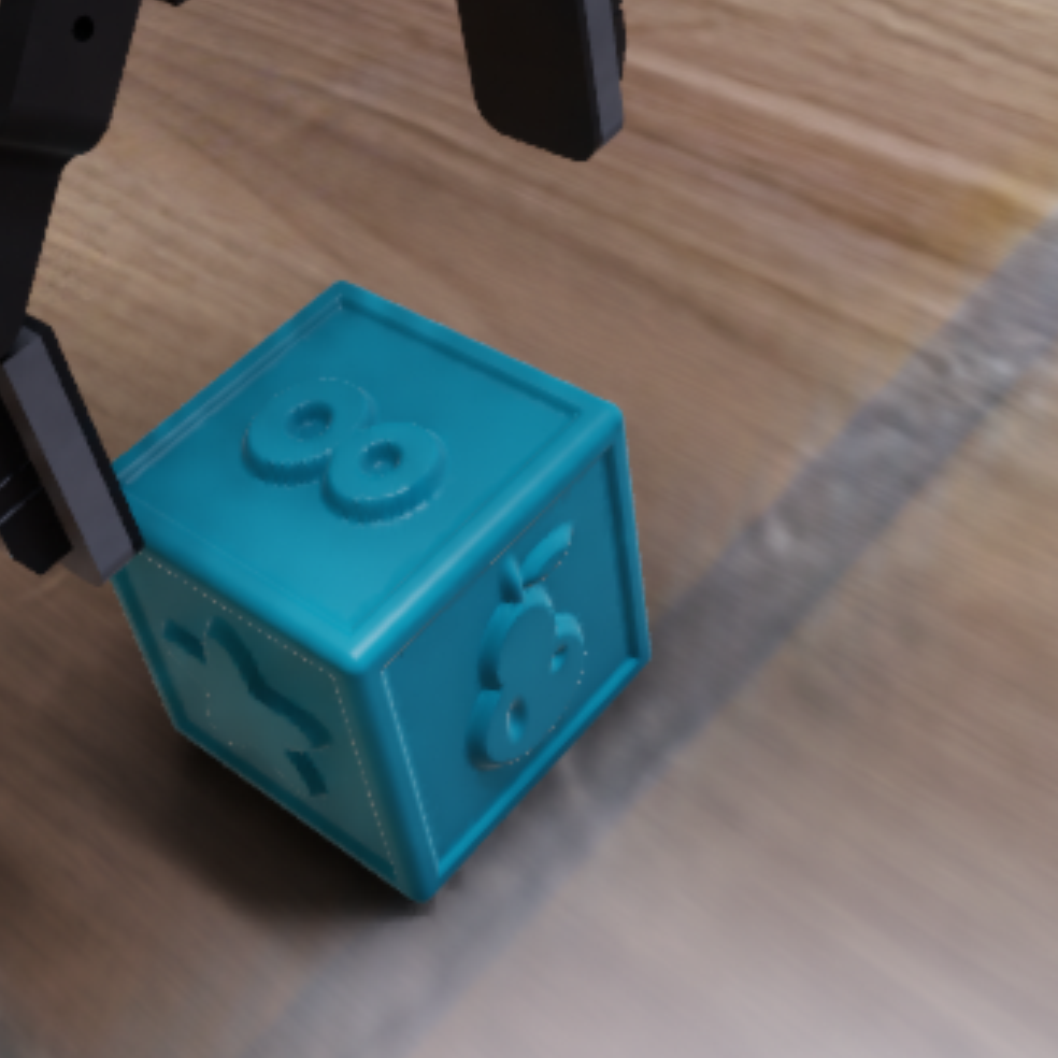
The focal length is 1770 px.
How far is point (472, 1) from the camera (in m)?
0.242
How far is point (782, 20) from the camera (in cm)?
39.5
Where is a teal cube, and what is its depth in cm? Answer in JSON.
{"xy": [372, 488], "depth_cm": 22.9}
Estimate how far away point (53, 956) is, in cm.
25.3
